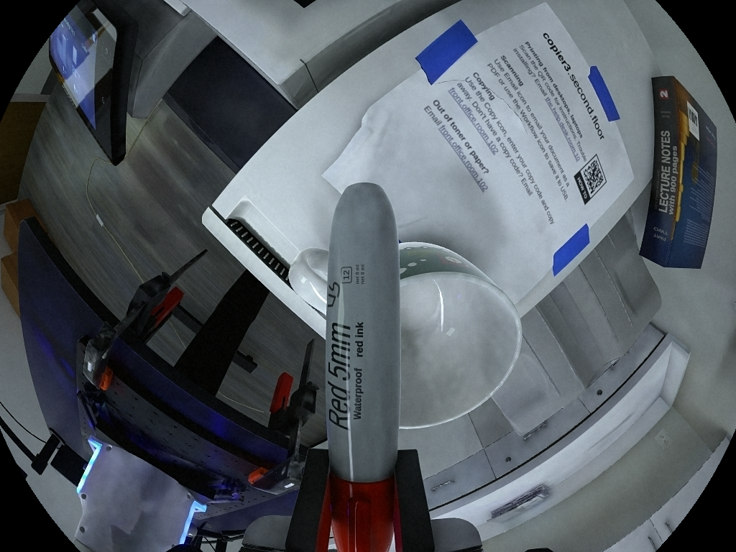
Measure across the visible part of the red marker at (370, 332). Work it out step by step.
Actual size ≈ 2.0 cm
Edges: (325, 332), (400, 332)
Size in pixels = 400 - 325 = 75 px
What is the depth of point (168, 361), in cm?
143.7
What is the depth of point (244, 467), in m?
0.237
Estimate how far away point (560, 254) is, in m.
0.226
